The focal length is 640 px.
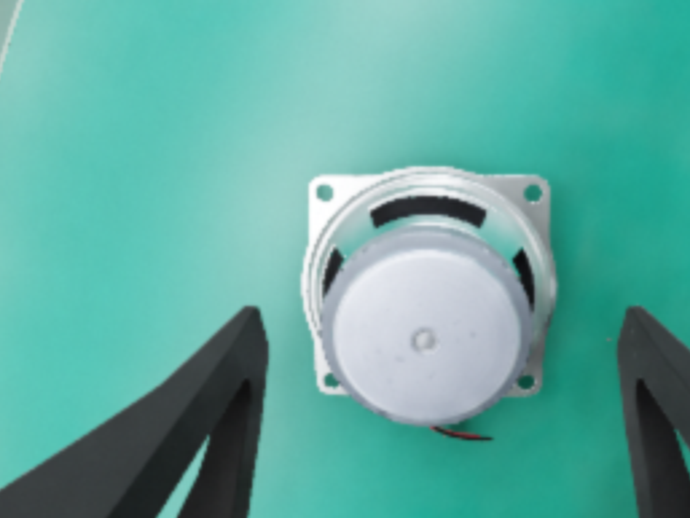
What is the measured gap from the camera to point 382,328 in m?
0.14

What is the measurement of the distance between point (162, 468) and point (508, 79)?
119 mm

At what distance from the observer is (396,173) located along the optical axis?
0.521 ft

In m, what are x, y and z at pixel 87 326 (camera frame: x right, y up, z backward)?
(-0.080, -0.024, -0.189)

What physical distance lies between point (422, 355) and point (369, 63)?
0.241 feet

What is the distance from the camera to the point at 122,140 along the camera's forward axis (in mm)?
171

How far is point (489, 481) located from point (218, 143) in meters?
0.12

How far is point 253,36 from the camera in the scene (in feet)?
0.52

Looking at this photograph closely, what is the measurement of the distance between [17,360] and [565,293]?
0.573 feet

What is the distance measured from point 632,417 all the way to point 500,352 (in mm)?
32

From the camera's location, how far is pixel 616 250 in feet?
0.52

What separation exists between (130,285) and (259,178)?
0.05 meters

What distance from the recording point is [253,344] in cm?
12.7

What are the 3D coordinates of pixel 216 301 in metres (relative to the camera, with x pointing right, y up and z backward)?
(-0.036, -0.013, -0.179)

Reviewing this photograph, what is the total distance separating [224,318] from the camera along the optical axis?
0.18 m

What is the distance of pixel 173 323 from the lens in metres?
0.18

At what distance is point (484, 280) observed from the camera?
0.13 metres

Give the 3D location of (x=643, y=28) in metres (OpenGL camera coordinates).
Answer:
(0.076, 0.057, -0.141)
